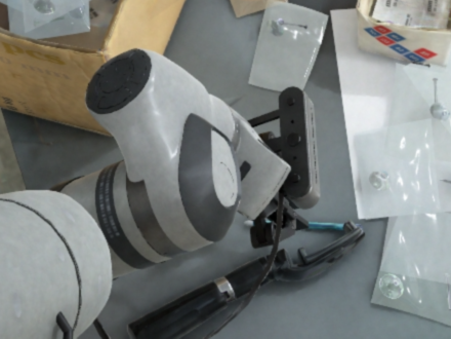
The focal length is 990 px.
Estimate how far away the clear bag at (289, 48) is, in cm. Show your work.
Real size: about 7.9 cm
Edges: (258, 40), (316, 55)
Apparent size = sqrt((316 - 258)^2 + (55 - 40)^2) = 60 px
Distance from the camera = focal length * real size / apparent size = 990 * 7.9 / 60 = 130.3 cm
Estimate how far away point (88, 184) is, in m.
0.862
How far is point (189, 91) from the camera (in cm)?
87.6
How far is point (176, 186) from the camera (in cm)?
81.9
